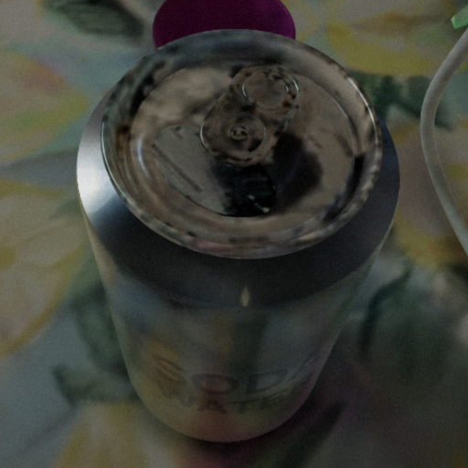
Is the soda can small enough across to fit a 6 in opening? True or false?
true

Let me know the depth of the soda can.
approximately 4.5 in

